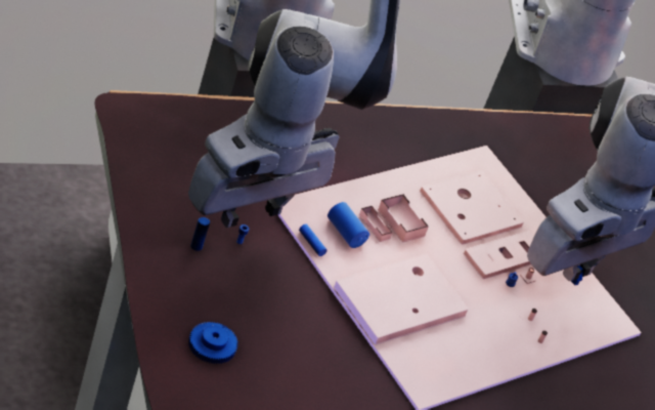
Range to the blue large cylinder near x=356, y=231 in centimeters?

Around 245 centimetres.

Give me the range from the camera to the blue medium cylinder near x=200, y=231. (Unit: centimeters)

I'd estimate 238 centimetres.

Looking at this photo, what's the depth of the blue thin rod near x=306, y=228 in centimeters?

The depth is 246 centimetres.

Depth of the spot at pixel x=29, y=323 from the viewer in centimeters?

335 centimetres, roughly.

Is the spot at pixel x=181, y=342 less than 500 centimetres away from where the picture was taken? True or false?

true

need distance the blue large cylinder near x=356, y=231 to the blue medium cylinder near x=200, y=231
(Unit: centimeters)

Around 22 centimetres, point to point.

Please report the distance between the lens and the spot at pixel x=404, y=278. (Unit: centimeters)

244 centimetres from the camera.

